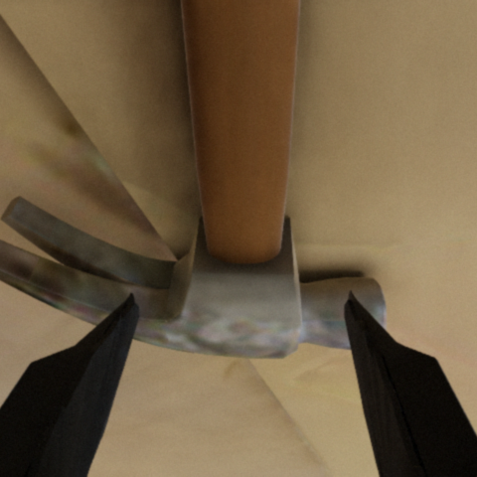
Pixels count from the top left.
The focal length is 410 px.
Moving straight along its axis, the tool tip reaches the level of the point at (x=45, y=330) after 8.2 centimetres.
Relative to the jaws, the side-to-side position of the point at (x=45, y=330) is 11.7 centimetres left.
